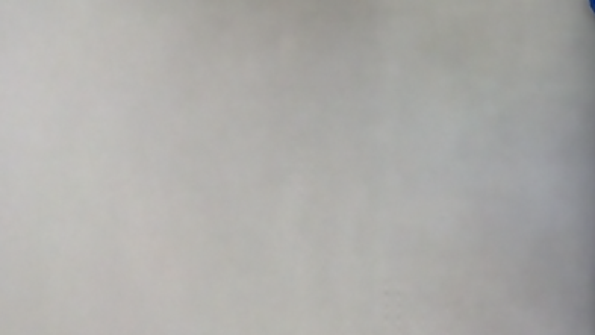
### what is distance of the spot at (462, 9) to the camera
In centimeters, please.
36.5 centimeters from the camera.

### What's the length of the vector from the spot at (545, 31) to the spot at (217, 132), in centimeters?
The distance is about 19.3 centimeters.

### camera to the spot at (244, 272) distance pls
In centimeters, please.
Depth: 38.2 centimeters.

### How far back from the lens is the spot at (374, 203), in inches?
14.8 inches or so.

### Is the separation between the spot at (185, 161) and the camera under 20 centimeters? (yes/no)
No

